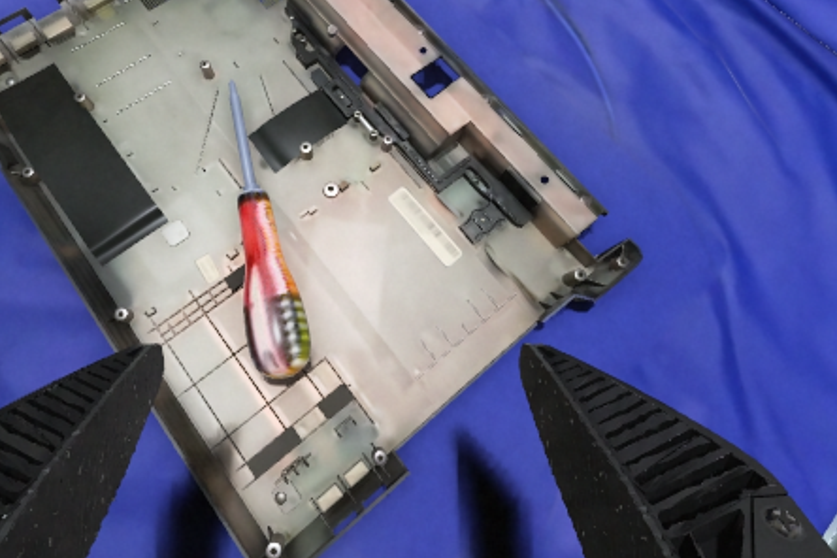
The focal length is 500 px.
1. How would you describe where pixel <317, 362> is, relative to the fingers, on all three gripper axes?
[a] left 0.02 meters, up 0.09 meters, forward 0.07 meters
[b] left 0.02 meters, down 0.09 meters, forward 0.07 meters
b
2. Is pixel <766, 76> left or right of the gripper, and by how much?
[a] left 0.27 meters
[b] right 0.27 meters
b
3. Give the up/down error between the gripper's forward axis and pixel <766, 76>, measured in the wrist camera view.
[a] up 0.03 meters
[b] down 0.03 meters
a
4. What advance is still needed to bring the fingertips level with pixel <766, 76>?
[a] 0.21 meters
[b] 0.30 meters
a
